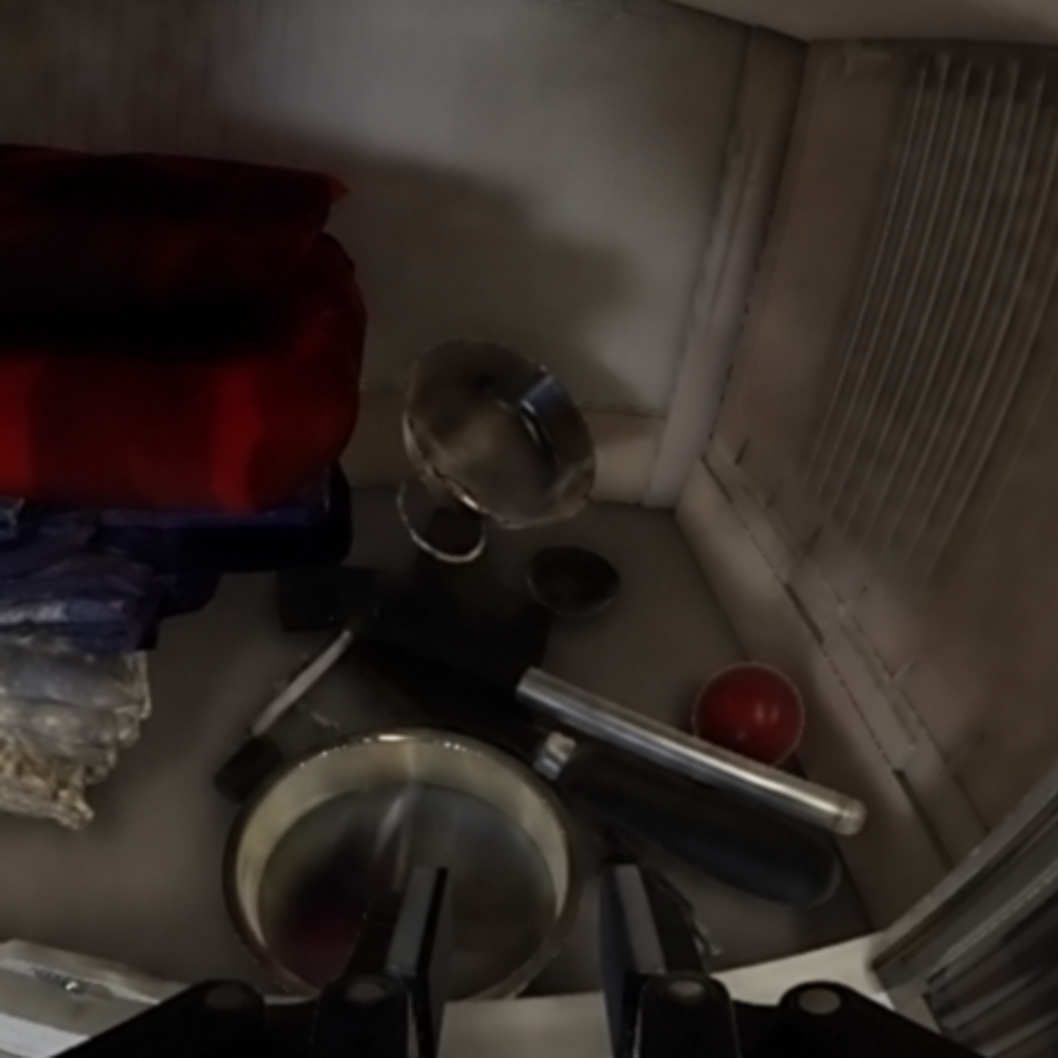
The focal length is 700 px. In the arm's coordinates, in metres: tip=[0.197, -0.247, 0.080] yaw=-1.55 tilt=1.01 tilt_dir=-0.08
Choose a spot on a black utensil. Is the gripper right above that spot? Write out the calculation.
Black utensil: pixel (681, 821)
Spot straight below the gripper: (488, 992)
Gap right in the image: about 0.051 m
Gap up in the image: about 0.046 m
Image right, in the arm's axes = (cos(yaw), sin(yaw)) = (cos(-1.55), sin(-1.55)) = (0.021, -1.000)
Image up, in the arm's axes = (-sin(yaw), cos(yaw)) = (1.000, 0.021)
Move = gap right * image right + gap up * image up = 0.051 * (0.021, -1.000) + 0.046 * (1.000, 0.021) = (0.047, -0.050) m
Goal = tip + move = (0.197, -0.247) + (0.047, -0.050) = (0.244, -0.297) m
Length of the move = sqrt(0.047^2 + (-0.050)^2) = 0.069 m
Lined up (within 0.02 m)? 0.069 >= 0.02, so no
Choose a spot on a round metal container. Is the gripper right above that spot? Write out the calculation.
Round metal container: pixel (533, 468)
Spot straight below the gripper: (488, 992)
Gap right in the image: about 0.008 m
Gap up in the image: about 0.197 m
Image right, in the arm's axes = (cos(yaw), sin(yaw)) = (cos(-1.55), sin(-1.55)) = (0.021, -1.000)
Image up, in the arm's axes = (-sin(yaw), cos(yaw)) = (1.000, 0.021)
Move = gap right * image right + gap up * image up = 0.008 * (0.021, -1.000) + 0.197 * (1.000, 0.021) = (0.197, -0.004) m
Goal = tip + move = (0.197, -0.247) + (0.197, -0.004) = (0.394, -0.251) m
Length of the move = sqrt(0.197^2 + (-0.004)^2) = 0.197 m
Lined up (within 0.02 m)? 0.197 >= 0.02, so no
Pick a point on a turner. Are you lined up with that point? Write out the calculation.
Turner: pixel (504, 661)
Spot straight below the gripper: (488, 992)
Gap right in the image: about 0.000 m
Gap up in the image: about 0.109 m
Image right, in the arm's axes = (cos(yaw), sin(yaw)) = (cos(-1.55), sin(-1.55)) = (0.021, -1.000)
Image up, in the arm's axes = (-sin(yaw), cos(yaw)) = (1.000, 0.021)
Move = gap right * image right + gap up * image up = 0.000 * (0.021, -1.000) + 0.109 * (1.000, 0.021) = (0.109, 0.002) m
Goal = tip + move = (0.197, -0.247) + (0.109, 0.002) = (0.306, -0.245) m
Length of the move = sqrt(0.109^2 + 0.002^2) = 0.109 m
Lined up (within 0.02 m)? 0.109 >= 0.02, so no
